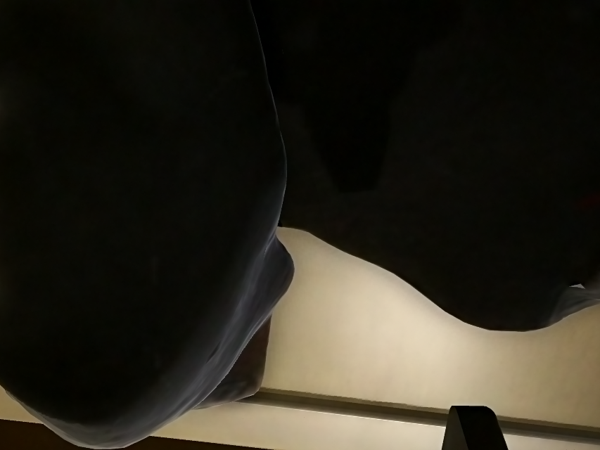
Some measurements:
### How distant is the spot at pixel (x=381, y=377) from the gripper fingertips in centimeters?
Around 7.2 centimeters to the spot at pixel (x=381, y=377).

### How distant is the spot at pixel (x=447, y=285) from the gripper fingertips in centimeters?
Around 6.2 centimeters to the spot at pixel (x=447, y=285).

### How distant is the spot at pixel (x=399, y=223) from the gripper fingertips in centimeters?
Around 5.4 centimeters to the spot at pixel (x=399, y=223).

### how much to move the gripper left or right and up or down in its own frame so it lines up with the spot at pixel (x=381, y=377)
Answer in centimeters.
The gripper should go 4.5 centimeters right and 3.6 centimeters down.

